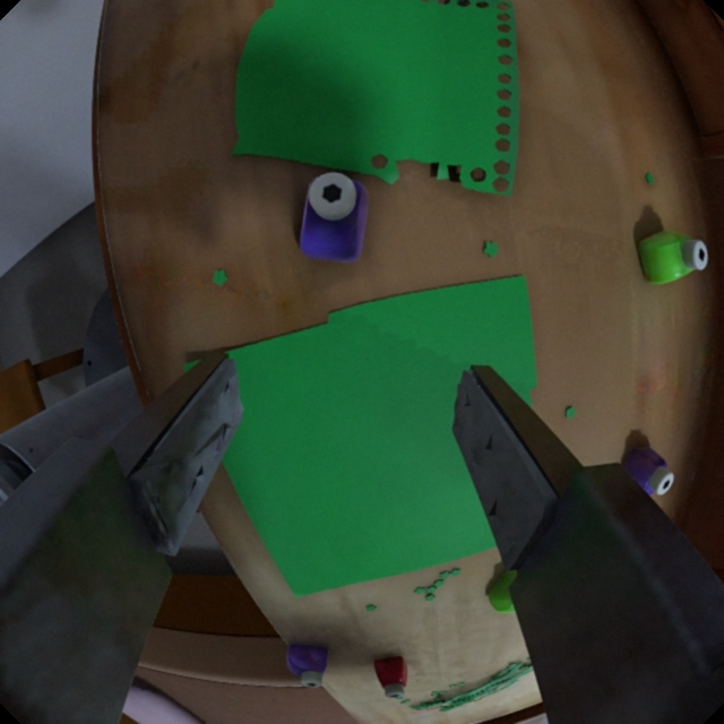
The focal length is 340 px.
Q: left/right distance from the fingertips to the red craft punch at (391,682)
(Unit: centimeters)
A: 2.7 right
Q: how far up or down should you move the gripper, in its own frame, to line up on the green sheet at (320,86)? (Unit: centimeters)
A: 10.1 up
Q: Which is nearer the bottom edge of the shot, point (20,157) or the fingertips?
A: the fingertips
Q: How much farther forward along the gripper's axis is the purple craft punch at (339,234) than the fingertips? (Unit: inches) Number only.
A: 2.4
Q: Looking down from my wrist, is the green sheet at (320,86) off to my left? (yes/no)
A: yes
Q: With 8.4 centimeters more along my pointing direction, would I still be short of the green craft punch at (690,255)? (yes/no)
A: no
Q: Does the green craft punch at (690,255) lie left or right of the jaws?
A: right
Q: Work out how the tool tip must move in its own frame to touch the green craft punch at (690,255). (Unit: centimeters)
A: 16.8 right / 4.1 up / 5.6 forward
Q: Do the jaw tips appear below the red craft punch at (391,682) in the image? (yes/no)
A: no
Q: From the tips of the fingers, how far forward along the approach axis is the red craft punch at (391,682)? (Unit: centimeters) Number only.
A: 0.9
